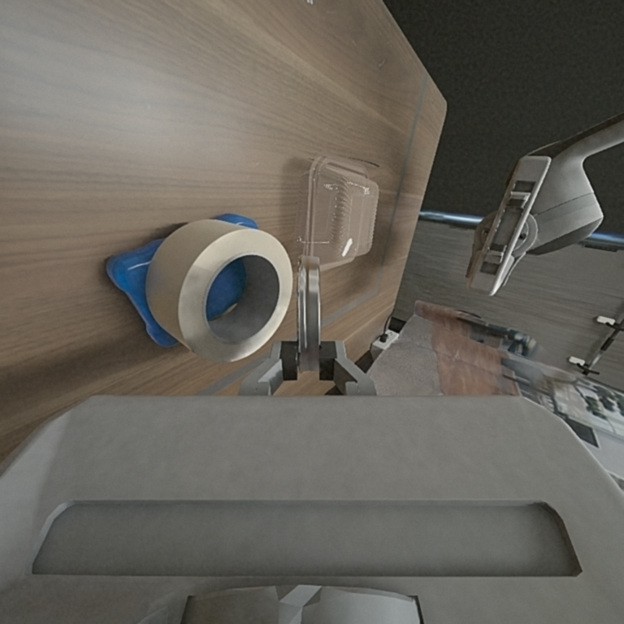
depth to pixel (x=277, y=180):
28.7 cm.
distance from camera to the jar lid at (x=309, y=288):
14.3 cm.
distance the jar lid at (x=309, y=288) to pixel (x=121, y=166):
16.2 cm.
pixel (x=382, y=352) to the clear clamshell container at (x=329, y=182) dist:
60.5 cm.
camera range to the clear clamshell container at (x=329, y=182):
27.9 cm.
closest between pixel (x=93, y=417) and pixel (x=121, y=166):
Pixel (x=93, y=417).
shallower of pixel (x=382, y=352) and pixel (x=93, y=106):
Pixel (x=93, y=106).
